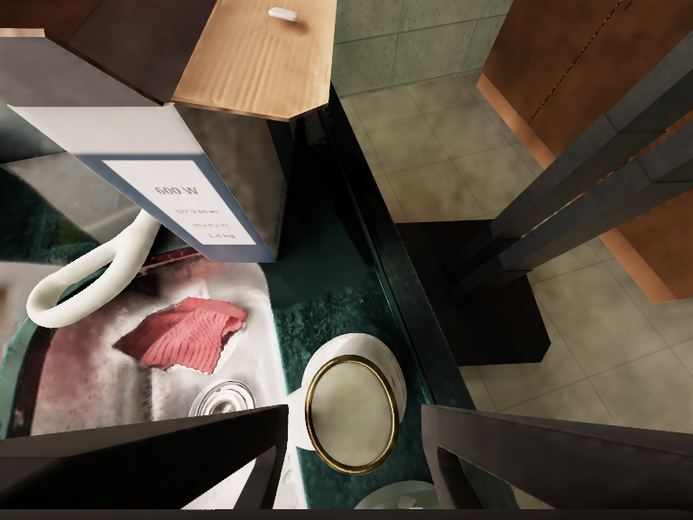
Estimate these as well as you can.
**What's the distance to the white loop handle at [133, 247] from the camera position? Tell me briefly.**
I'd estimate 29.5 cm.

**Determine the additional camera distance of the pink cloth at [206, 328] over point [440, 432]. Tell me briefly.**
Looks like 33.7 cm.

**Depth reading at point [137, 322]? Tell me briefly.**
Depth: 41.5 cm.

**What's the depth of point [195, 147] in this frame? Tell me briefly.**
Maybe 14.8 cm.

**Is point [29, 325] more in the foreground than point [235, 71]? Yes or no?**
no

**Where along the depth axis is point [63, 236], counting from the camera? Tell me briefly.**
I'd say 33.4 cm.

